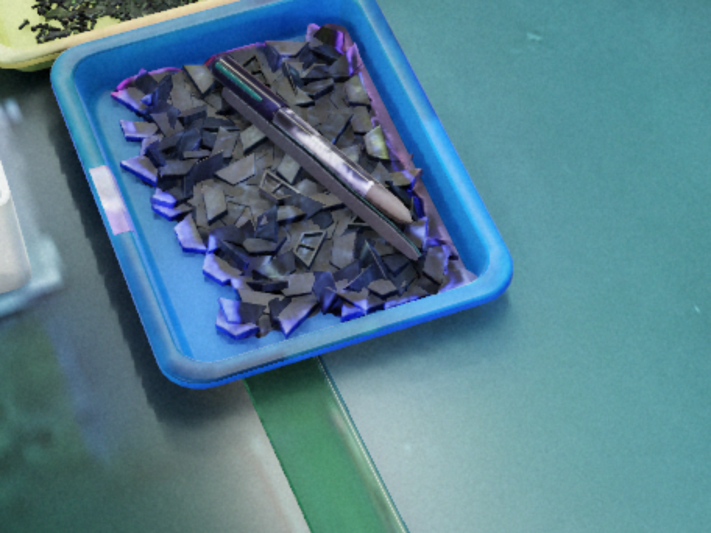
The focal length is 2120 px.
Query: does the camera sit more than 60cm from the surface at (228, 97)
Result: yes
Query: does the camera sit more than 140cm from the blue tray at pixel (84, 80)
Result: no
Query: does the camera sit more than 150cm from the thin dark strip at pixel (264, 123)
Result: no
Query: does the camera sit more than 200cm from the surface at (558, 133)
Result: no
